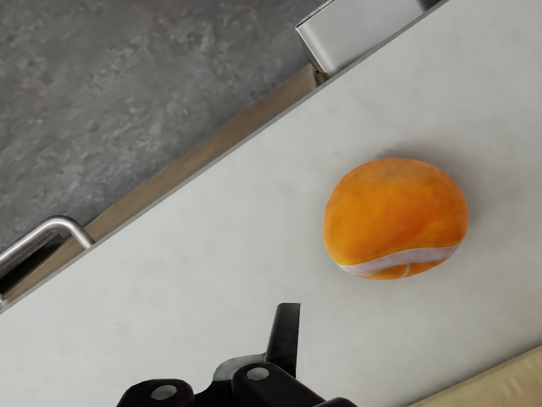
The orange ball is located 4.0 cm from the end effector's fingertips.
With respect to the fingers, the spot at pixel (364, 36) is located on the left.
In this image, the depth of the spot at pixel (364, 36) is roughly 27.2 cm.
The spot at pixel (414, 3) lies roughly 16.9 cm from the fingertips.
